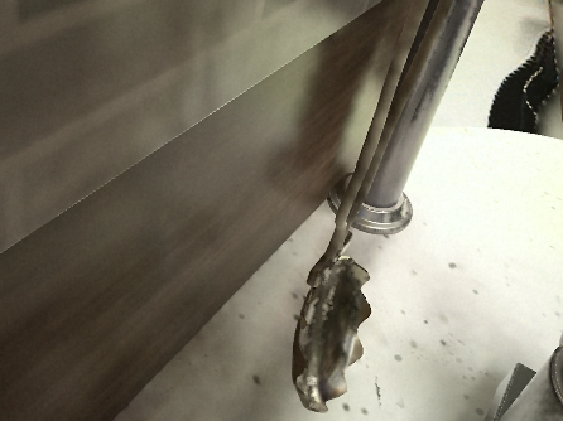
Query: Depth reading at the hanging utensil at (332, 353)?
Result: 19.3 centimeters
Query: Distance of the point at (58, 68) from the lens?
Result: 8.3 centimeters
Query: Estimate how far from the lens the point at (230, 250) is.
Result: 25.8 centimeters
